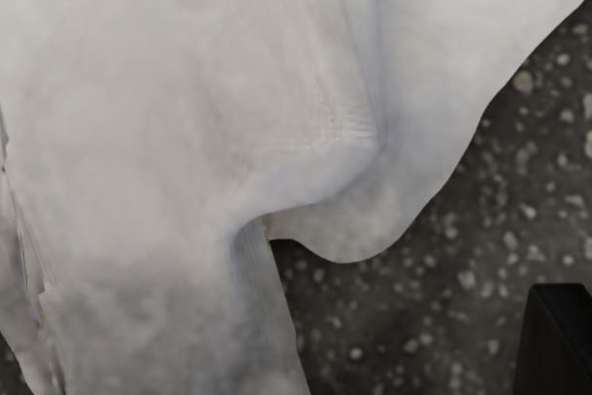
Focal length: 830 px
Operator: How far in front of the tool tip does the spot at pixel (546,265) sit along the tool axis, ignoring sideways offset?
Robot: 1.8 cm ahead.
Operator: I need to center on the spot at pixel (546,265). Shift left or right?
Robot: That's right.
